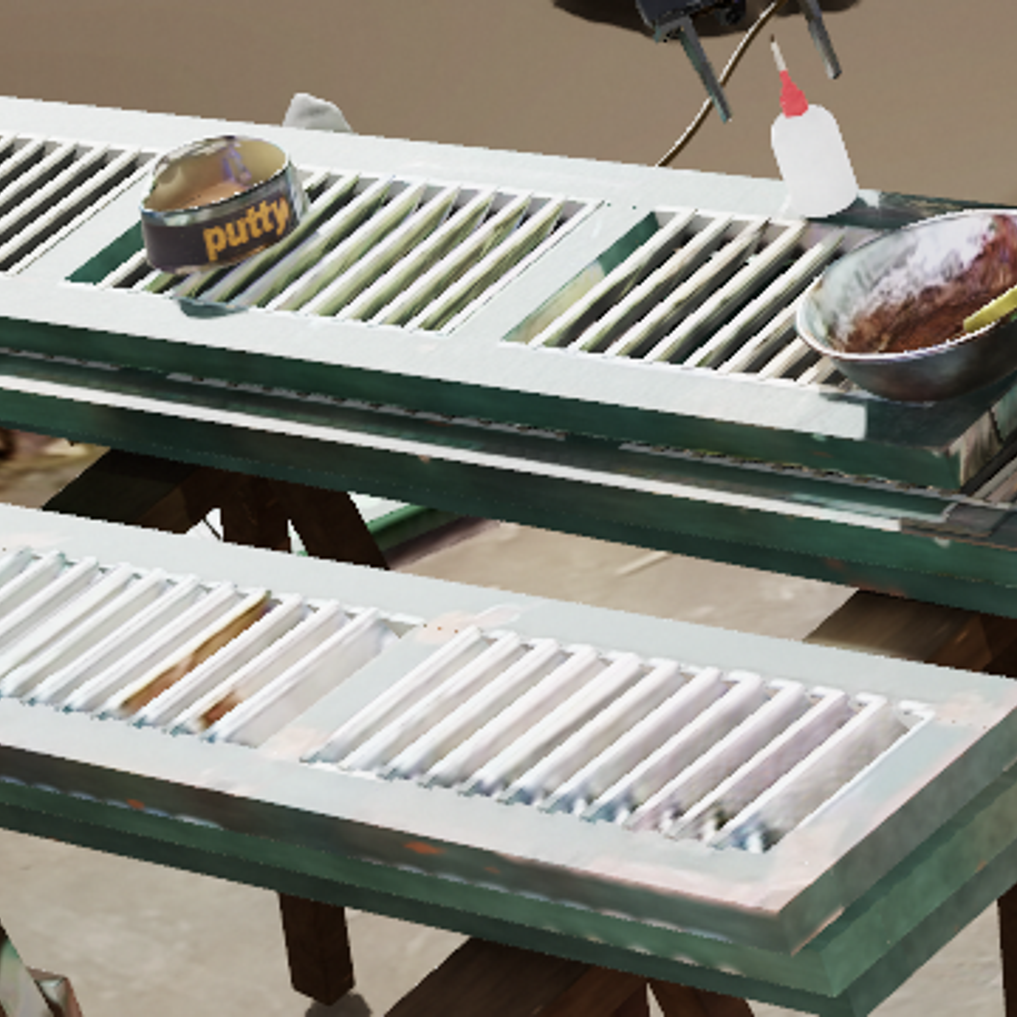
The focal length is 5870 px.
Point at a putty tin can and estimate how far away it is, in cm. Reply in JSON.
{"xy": [233, 199], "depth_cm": 503.4}
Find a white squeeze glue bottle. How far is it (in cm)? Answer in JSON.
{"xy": [815, 156], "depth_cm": 477.8}
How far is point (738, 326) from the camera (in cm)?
468.9
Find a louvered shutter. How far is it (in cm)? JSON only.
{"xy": [241, 713], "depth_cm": 436.1}
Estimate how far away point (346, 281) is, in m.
4.97
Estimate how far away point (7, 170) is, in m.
5.38
